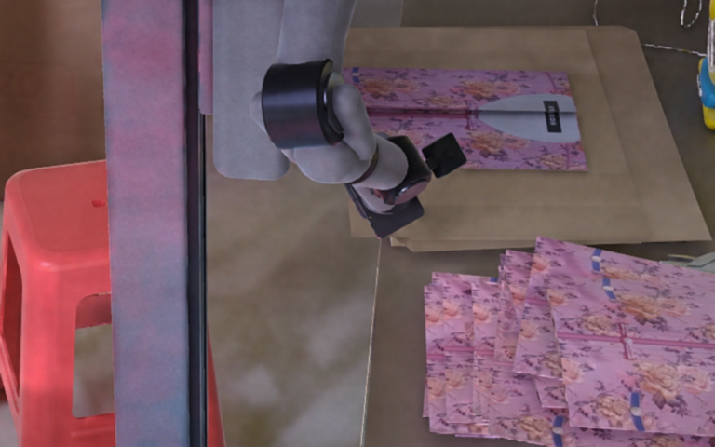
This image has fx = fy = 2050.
The depth at point (667,163) is 2.77 m.
The range from the camera to point (380,50) is 3.01 m.
The camera sees point (157,327) at a depth of 2.65 m.
The estimated distance from point (157,327) to point (117,35) is 0.42 m.
The estimated depth of point (117,35) from the camera is 2.43 m.
Point (166,102) and point (122,434) are 0.52 m apart.
The z-distance from the camera to point (166,102) is 2.47 m.
